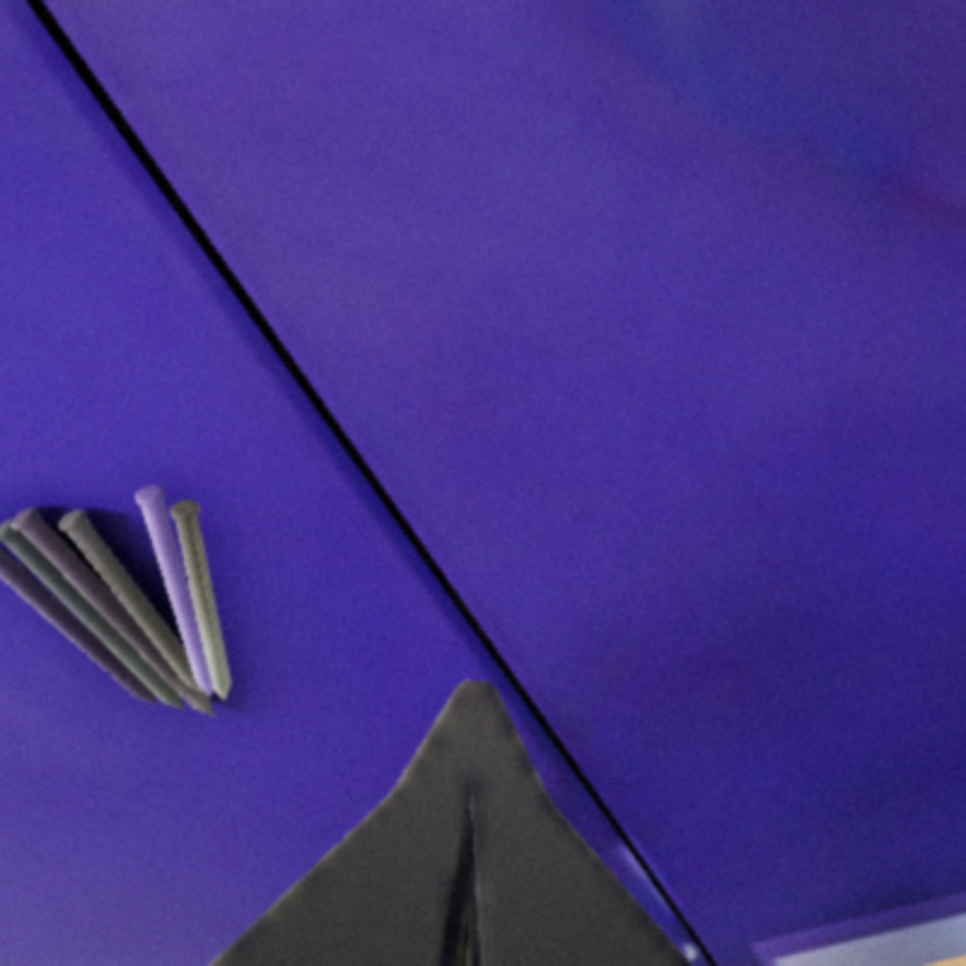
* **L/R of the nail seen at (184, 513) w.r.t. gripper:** Left
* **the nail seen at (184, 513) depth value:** 6 in
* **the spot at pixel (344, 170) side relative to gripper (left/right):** Left
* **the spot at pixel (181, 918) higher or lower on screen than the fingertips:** Lower
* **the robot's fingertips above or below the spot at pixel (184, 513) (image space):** Below
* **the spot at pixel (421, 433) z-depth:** 6 in
